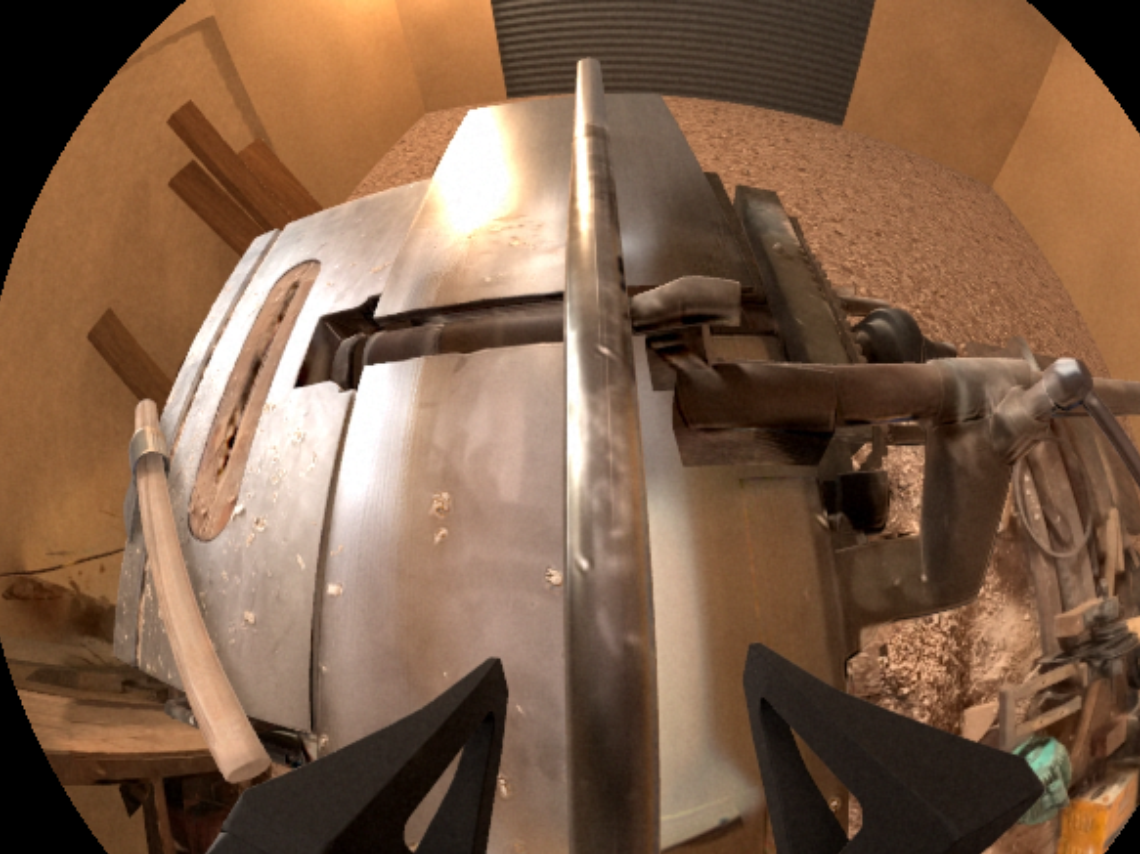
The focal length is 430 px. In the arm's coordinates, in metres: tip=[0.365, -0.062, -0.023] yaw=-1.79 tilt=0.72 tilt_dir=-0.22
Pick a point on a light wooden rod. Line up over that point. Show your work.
Light wooden rod: at (218, 720)
Where the gripper would land: (623, 670)
Error right in the image ≈ -0.282 m
Error up in the image ≈ -0.075 m
Image right, in the arm's axes = (cos(yaw), sin(yaw)) = (cos(-1.79), sin(-1.79)) = (-0.217, -0.976)
Image up, in the arm's axes = (-sin(yaw), cos(yaw)) = (0.976, -0.217)
Move = error right × image right + error up × image up = -0.282 × (-0.217, -0.976) + (-0.075) × (0.976, -0.217) = (-0.012, 0.292) m
Target = tip + move = (0.365, -0.062) + (-0.012, 0.292) = (0.353, 0.230) m
Length of the move = √((-0.012)² + 0.292²) = 0.292 m
Lined up before the move (within 0.02 m)? 0.292 ≥ 0.02, so no
